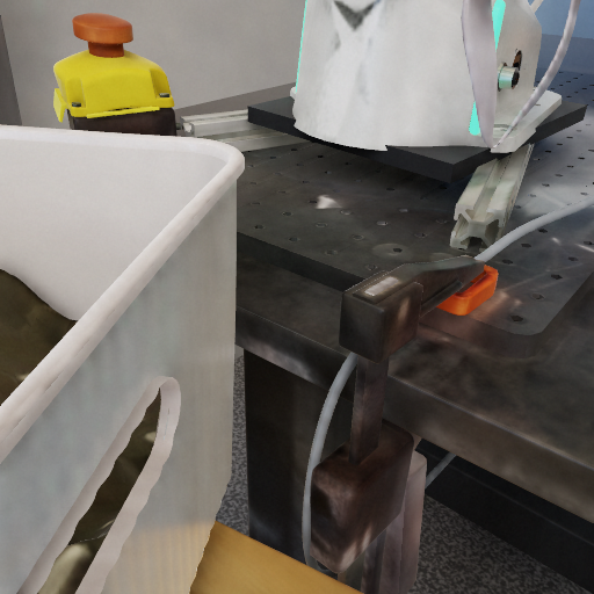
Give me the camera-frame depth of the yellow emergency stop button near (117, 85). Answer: 44 cm
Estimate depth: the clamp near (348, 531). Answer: 27 cm
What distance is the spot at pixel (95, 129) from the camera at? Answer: 44 cm
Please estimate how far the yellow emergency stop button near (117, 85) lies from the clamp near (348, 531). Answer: 33 cm
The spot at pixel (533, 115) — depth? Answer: 43 cm
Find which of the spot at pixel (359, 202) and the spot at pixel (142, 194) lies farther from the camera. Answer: the spot at pixel (359, 202)
